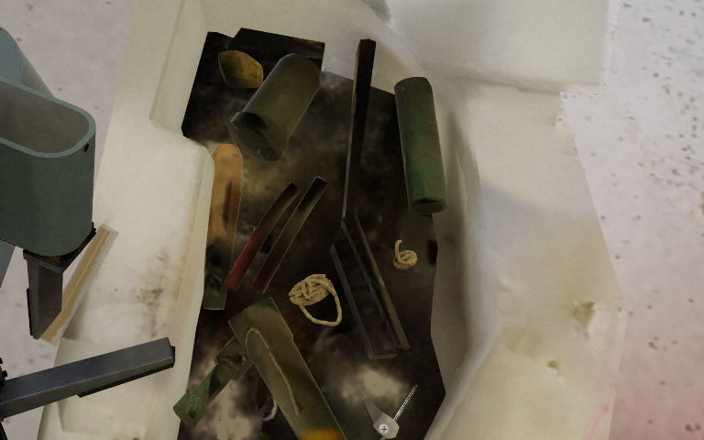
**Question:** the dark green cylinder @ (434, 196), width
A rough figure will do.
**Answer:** 4 cm

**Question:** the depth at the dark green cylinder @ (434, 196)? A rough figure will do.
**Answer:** 69 cm

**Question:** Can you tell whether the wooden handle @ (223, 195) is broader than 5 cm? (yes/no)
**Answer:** No

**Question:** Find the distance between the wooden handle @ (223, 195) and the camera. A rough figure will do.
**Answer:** 68 cm

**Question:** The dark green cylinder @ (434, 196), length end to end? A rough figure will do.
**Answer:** 13 cm

